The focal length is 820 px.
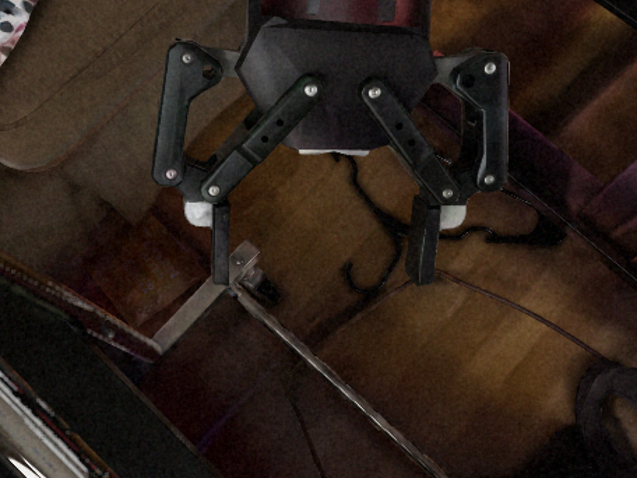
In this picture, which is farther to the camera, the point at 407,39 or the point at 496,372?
the point at 496,372

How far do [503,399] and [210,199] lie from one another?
2.733 ft

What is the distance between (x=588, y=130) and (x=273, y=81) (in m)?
0.94

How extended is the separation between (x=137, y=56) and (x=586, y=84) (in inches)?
27.84

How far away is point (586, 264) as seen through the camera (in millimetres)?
1131

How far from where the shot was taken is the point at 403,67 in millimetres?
337

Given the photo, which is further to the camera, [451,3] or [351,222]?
[451,3]

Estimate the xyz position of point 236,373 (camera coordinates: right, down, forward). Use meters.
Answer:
(-0.110, 0.181, 1.093)

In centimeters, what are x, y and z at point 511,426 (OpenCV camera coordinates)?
(25.1, 24.4, 107.7)

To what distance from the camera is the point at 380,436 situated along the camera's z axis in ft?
3.52

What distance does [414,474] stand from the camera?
41.79 inches

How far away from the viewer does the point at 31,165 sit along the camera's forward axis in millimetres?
770

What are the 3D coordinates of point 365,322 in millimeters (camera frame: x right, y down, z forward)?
(63, 113, 1111)

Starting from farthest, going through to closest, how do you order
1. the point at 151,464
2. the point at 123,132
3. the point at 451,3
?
the point at 451,3
the point at 123,132
the point at 151,464

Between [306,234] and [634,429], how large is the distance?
497 millimetres

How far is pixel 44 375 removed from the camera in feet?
2.11

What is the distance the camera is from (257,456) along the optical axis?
106.6 cm

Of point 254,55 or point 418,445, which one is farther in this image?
point 418,445

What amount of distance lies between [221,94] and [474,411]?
54.3 centimetres

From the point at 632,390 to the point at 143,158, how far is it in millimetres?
676

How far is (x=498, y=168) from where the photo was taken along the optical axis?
35.6 centimetres

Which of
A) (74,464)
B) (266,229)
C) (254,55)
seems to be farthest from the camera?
(266,229)

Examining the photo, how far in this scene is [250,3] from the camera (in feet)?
1.06
